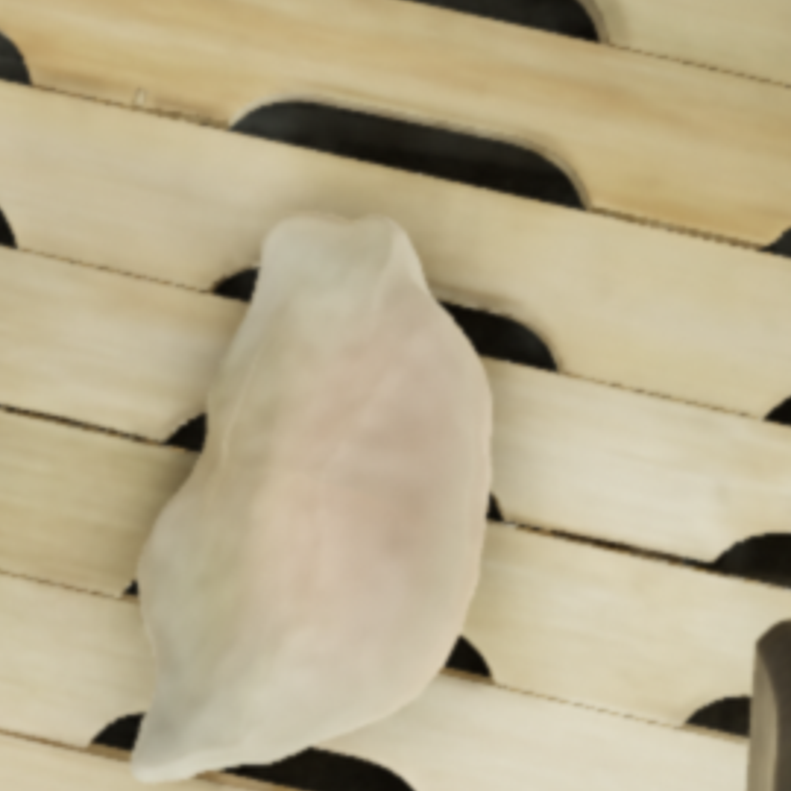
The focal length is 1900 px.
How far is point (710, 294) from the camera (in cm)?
16.4
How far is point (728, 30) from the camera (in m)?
0.16
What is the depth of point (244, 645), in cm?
14.8
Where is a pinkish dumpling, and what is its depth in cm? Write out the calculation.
Position in the image: (379, 505)
Edge pixels: (233, 767), (423, 275)
Size in the image = sqrt((423 - 233)**2 + (767 - 275)**2) = 527 px
True size ~ 4.1 cm
Depth = focal length * true size / size in the image = 1900 * 4.1 / 527 = 14.8 cm
